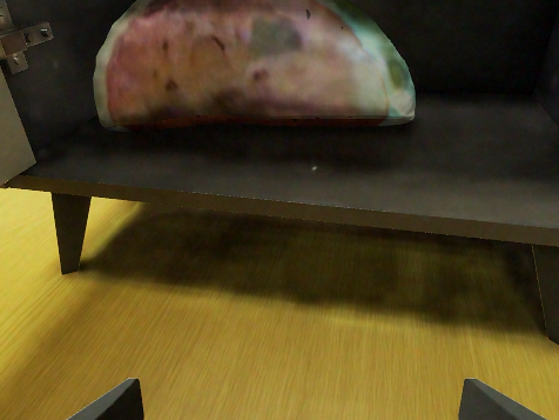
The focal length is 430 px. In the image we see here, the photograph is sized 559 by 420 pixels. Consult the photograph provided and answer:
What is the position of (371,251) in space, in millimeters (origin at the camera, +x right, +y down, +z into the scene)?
(109, 49, 502)

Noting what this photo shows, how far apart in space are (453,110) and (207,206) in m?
0.326

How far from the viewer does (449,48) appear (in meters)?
0.539

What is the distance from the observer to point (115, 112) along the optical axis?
0.436 m

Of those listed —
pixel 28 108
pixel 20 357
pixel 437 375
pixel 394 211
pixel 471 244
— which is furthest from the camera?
pixel 471 244

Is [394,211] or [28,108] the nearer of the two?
[394,211]

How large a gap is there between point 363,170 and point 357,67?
0.307 ft

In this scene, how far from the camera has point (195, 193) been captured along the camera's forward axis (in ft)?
1.196

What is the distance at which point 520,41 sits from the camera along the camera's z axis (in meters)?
0.516

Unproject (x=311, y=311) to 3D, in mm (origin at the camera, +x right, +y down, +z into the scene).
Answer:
(32, 101, 425)

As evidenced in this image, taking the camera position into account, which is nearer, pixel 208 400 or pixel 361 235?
pixel 208 400

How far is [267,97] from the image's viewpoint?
0.397m

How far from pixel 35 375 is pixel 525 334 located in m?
0.440

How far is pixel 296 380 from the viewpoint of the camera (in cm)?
35.9

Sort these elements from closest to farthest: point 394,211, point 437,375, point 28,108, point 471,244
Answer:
point 394,211 → point 437,375 → point 28,108 → point 471,244

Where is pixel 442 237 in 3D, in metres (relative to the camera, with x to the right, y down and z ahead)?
(0.199, 0.033, 0.521)

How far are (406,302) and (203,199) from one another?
0.228m

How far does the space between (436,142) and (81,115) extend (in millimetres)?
399

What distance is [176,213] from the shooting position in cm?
58.4

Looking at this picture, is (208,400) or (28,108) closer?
(208,400)

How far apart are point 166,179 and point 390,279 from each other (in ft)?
0.839

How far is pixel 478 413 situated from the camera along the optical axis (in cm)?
10.2

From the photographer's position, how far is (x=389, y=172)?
38.4cm
